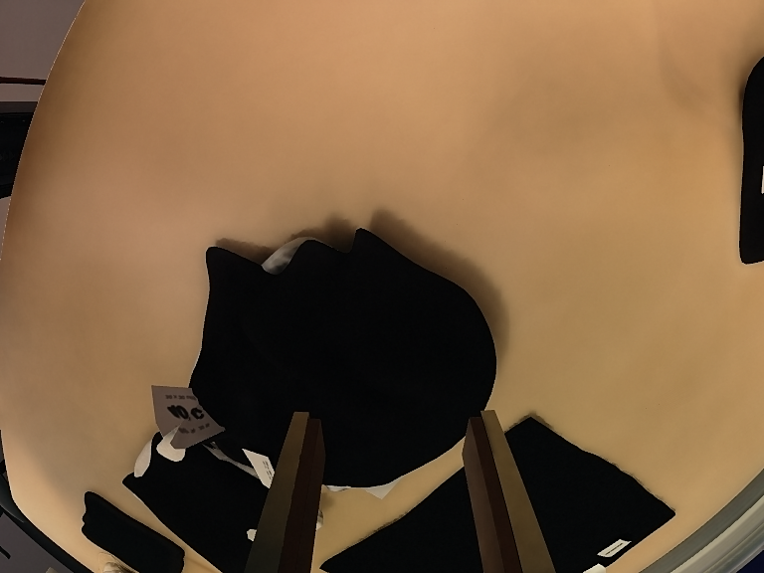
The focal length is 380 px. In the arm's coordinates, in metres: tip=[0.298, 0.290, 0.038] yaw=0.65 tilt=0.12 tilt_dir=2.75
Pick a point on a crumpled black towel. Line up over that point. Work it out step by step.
Crumpled black towel: pixel (308, 351)
Spot straight below the gripper: (402, 283)
Error right in the image ≈ -0.048 m
Error up in the image ≈ -0.031 m
Image right, in the arm's axes = (cos(yaw), sin(yaw)) = (cos(0.65), sin(0.65)) = (0.796, 0.605)
Image up, in the arm's axes = (-sin(yaw), cos(yaw)) = (-0.605, 0.796)
Move = error right × image right + error up × image up = -0.048 × (0.796, 0.605) + (-0.031) × (-0.605, 0.796) = (-0.019, -0.054) m
Target = tip + move = (0.298, 0.290) + (-0.019, -0.054) = (0.279, 0.236) m
Length of the move = √((-0.019)² + (-0.054)²) = 0.057 m
Lined up to begin with (within 0.02 m)? 0.057 ≥ 0.02, so no
